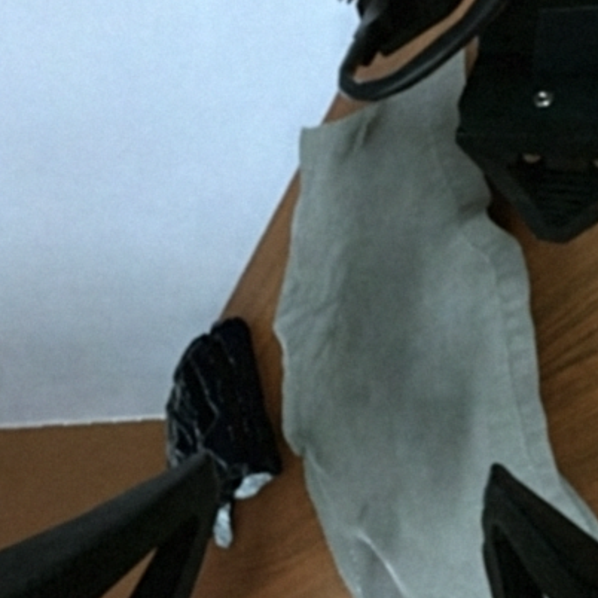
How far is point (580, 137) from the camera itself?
0.09 m

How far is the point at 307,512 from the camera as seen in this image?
1.257ft

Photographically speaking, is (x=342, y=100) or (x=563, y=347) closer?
(x=563, y=347)

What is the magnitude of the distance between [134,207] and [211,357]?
0.20 meters

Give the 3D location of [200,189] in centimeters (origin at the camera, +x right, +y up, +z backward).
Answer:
(-10.2, 12.3, -51.6)

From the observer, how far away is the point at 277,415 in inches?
18.50

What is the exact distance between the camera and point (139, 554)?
0.211 ft

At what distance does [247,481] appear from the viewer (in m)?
0.43

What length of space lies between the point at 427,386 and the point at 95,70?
415 millimetres

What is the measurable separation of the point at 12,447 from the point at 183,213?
1.779 ft

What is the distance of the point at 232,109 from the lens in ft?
1.50

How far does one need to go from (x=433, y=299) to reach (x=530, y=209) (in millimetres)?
91

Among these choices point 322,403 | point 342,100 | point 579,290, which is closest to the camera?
point 579,290

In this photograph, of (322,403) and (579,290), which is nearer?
(579,290)

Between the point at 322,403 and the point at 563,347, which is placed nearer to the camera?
the point at 563,347

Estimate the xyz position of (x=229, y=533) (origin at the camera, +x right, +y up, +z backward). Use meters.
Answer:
(-0.086, -0.355, -0.517)

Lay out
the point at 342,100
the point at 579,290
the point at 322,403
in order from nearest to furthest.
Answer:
the point at 579,290 < the point at 322,403 < the point at 342,100

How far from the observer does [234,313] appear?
2.080ft

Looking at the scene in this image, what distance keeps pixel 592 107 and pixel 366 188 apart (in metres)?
0.22

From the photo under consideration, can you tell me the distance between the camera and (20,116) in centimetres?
43.3

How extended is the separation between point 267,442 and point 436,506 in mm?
295

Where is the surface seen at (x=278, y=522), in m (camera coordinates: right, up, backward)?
(-0.014, -0.289, -0.428)

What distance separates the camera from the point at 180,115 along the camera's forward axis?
17.88 inches
